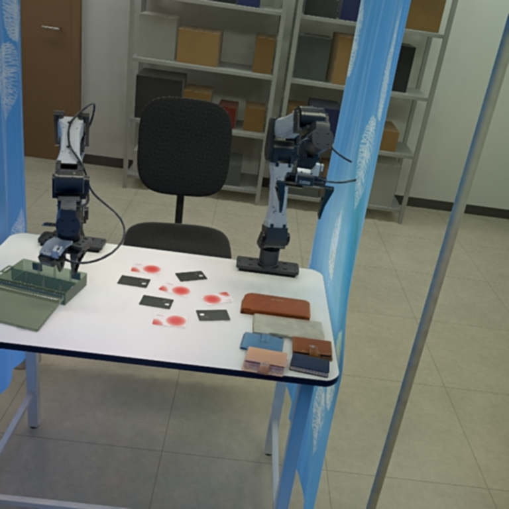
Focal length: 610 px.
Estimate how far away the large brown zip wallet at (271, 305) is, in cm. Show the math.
Actual size ≈ 19.5 cm
Edges: (241, 302), (310, 309)
Apparent size = √((310 - 241)² + (309 - 302)²) = 69 px
Depth = focal length · actual size / apparent size = 610 · 19.5 / 69 = 172.4 cm
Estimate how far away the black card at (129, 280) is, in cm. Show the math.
Actual size ≈ 8.5 cm
Edges: (119, 279), (148, 283)
Apparent size = √((148 - 119)² + (283 - 279)²) = 29 px
Depth = focal length · actual size / apparent size = 610 · 8.5 / 29 = 178.8 cm
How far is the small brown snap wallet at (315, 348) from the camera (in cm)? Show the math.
Actual size ≈ 10.1 cm
Edges: (292, 346), (331, 351)
Apparent size = √((331 - 292)² + (351 - 346)²) = 39 px
Depth = focal length · actual size / apparent size = 610 · 10.1 / 39 = 158.0 cm
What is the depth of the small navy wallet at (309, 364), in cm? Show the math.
Actual size ≈ 9.4 cm
Edges: (291, 361), (329, 369)
Apparent size = √((329 - 291)² + (369 - 361)²) = 39 px
Depth = focal length · actual size / apparent size = 610 · 9.4 / 39 = 147.0 cm
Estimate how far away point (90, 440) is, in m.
2.18
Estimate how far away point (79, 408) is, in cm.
232.2
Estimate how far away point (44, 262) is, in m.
1.48
